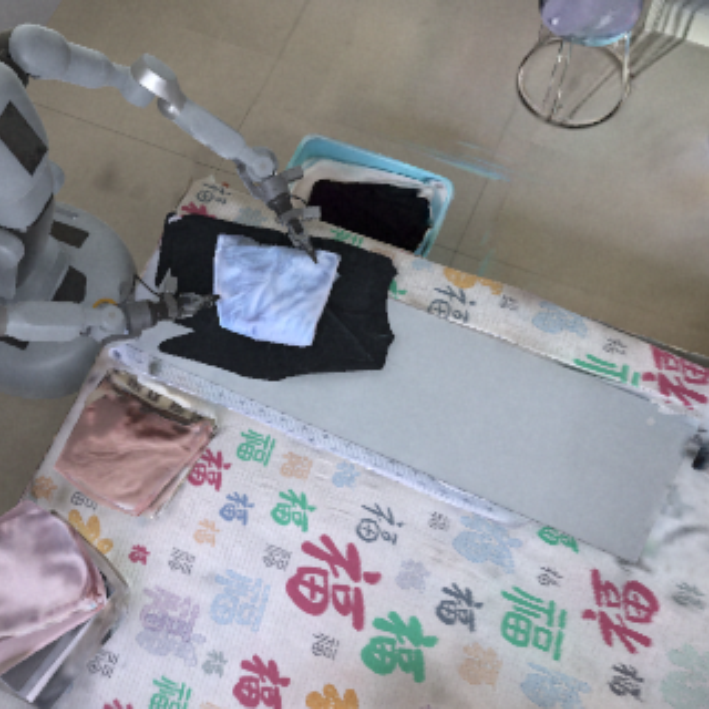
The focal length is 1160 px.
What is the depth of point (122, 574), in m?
2.693
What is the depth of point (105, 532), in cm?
273.8
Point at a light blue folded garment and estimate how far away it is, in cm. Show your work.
Pixel: (280, 298)
Edge pixels: (215, 280), (325, 301)
Size in the image = √((325 − 215)² + (301 − 280)²) = 112 px
Actual size ≈ 28.4 cm
Depth = focal length × actual size / size in the image = 1160 × 28.4 / 112 = 294.1 cm
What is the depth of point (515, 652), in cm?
258.8
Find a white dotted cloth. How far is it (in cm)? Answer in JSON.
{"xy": [393, 473], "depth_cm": 276.7}
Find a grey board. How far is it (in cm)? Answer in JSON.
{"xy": [492, 453], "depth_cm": 278.1}
